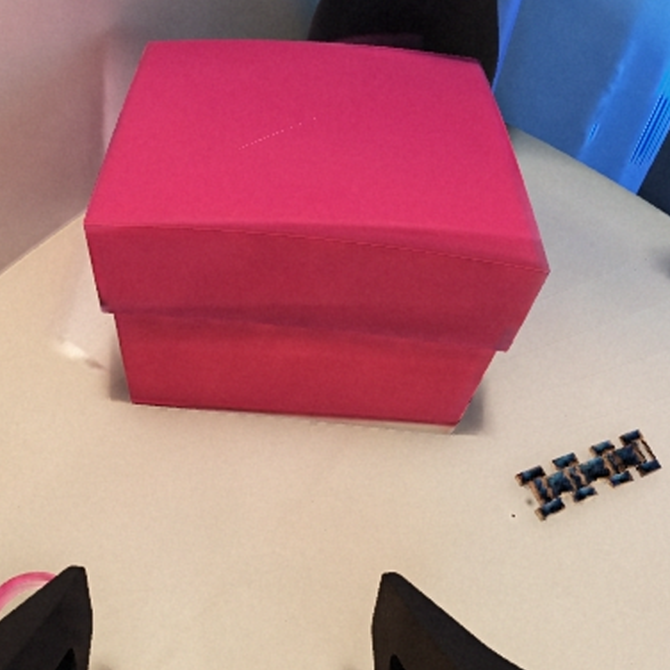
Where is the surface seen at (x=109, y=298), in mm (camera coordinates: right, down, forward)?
(-54, -10, 150)

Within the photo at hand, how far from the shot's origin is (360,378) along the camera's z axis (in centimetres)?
17.8

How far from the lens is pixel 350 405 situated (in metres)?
0.187

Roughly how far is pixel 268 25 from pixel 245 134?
0.155 metres

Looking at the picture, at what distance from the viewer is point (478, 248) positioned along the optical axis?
143 mm

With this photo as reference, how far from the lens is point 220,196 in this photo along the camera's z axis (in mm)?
142

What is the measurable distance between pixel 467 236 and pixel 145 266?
0.072 meters

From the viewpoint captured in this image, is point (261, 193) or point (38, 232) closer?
point (261, 193)

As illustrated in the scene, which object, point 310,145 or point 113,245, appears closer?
point 113,245

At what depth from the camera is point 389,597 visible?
0.101 meters

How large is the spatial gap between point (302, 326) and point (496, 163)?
6.8cm

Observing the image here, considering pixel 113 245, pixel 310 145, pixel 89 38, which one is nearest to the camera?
pixel 113 245

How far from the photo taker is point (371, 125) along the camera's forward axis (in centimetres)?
17.0

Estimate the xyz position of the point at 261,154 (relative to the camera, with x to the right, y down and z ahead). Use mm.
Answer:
(-17, -44, 155)

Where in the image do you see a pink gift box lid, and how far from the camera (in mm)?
[298,218], 140 mm

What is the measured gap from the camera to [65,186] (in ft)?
0.743

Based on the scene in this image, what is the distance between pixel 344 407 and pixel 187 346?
0.162ft

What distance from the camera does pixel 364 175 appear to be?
154 millimetres
